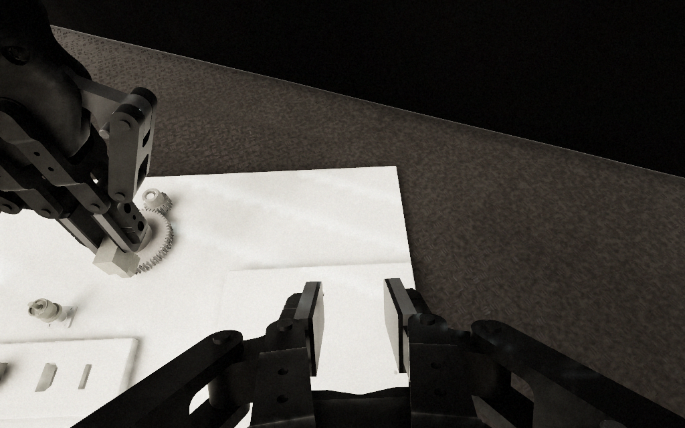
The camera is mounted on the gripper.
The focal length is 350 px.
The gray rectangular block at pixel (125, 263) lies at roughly 8.8 inches from the camera.
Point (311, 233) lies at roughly 12.3 inches from the camera.
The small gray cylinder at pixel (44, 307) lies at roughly 10.1 inches from the camera.
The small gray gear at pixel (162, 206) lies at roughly 12.5 inches from the camera.
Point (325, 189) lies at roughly 13.3 inches from the camera.
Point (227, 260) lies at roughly 11.8 inches from the camera.
